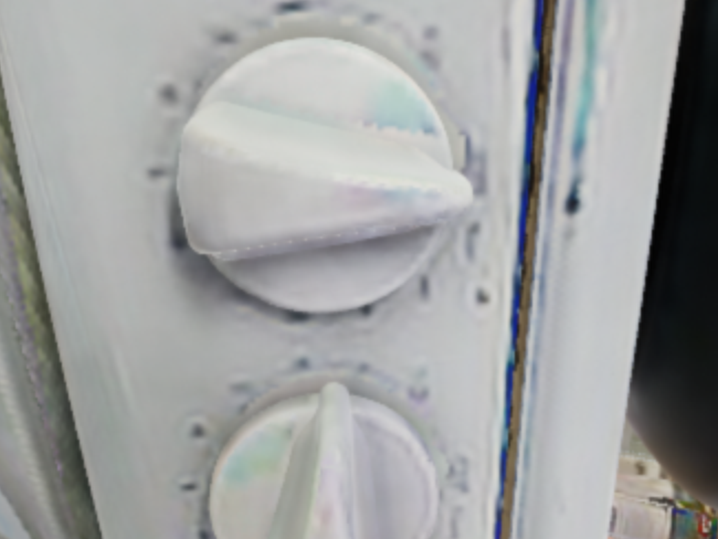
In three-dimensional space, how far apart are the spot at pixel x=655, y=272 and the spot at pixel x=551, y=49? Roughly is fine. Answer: 11 cm.
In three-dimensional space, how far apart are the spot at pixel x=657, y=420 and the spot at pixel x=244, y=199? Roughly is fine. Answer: 18 cm.
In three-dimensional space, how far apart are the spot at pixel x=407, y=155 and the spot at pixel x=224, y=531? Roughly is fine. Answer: 9 cm.
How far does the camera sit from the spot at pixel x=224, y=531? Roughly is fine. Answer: 14 cm.
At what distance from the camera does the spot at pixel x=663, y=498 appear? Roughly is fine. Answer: 44 cm.
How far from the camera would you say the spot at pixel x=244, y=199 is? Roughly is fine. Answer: 10 cm.
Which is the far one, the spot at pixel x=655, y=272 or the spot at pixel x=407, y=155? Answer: The spot at pixel x=655, y=272.
